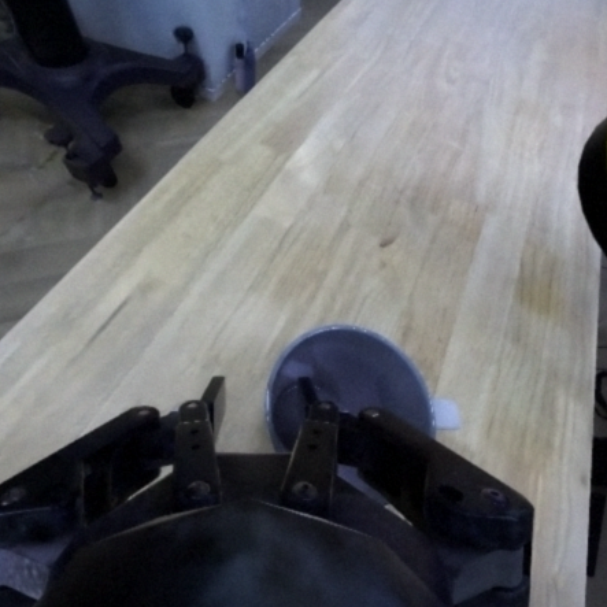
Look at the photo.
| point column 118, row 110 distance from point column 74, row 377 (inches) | 63.7 |
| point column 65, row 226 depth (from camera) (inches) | 40.2 |
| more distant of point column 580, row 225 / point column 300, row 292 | point column 580, row 225 |
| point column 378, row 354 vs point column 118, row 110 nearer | point column 378, row 354 |
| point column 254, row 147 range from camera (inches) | 15.3 |
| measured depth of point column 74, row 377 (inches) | 9.6 |
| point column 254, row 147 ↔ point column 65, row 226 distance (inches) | 41.8 |
